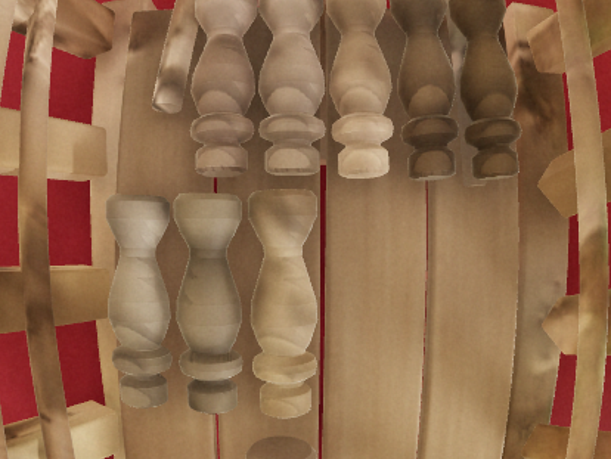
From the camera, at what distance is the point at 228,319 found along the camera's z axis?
0.140m

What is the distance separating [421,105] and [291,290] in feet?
0.237

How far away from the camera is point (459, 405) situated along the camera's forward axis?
0.159 meters

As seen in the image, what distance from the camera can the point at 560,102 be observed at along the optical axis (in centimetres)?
17.5

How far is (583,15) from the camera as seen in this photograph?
12.2 cm

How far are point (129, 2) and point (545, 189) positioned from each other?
0.629 ft

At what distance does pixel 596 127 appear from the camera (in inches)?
4.82

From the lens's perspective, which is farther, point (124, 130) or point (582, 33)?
point (124, 130)

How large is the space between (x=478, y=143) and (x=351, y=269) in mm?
62

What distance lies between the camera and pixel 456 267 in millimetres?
159

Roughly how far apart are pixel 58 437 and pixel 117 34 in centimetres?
16.0

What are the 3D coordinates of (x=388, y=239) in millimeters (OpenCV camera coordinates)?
(29, 4, 159)

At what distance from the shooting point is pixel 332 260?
0.158 metres

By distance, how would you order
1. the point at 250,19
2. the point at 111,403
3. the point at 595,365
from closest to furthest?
the point at 595,365
the point at 250,19
the point at 111,403

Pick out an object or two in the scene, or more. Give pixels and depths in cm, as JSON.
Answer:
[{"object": "turned wooden spindle", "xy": [486, 67], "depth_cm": 14.0}]

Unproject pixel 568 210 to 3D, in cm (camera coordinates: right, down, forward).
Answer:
(10.2, -0.6, 15.7)

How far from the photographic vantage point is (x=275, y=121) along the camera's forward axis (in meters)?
0.140

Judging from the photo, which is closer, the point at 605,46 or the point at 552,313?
the point at 605,46
